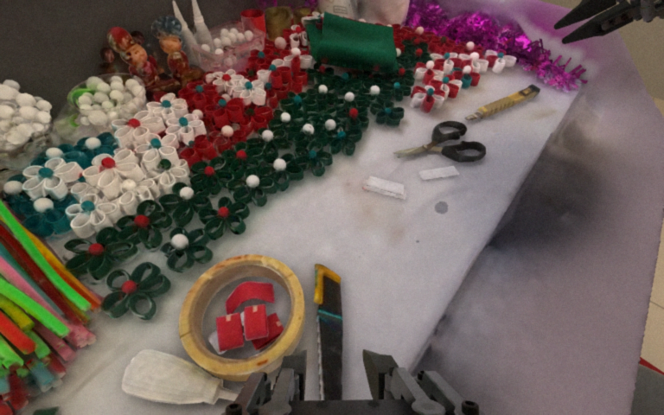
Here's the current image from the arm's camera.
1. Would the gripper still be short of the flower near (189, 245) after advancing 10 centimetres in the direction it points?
No
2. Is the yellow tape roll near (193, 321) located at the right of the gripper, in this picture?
No
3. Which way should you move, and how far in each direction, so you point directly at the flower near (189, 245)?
Left 12.4 centimetres; up 7.4 centimetres
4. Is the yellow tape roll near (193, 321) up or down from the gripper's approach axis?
Up
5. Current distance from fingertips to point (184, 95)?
About 35.3 centimetres
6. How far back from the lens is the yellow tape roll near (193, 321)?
About 22.6 centimetres
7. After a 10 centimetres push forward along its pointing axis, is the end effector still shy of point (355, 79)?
Yes
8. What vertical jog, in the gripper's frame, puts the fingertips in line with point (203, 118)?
Up 23.1 centimetres
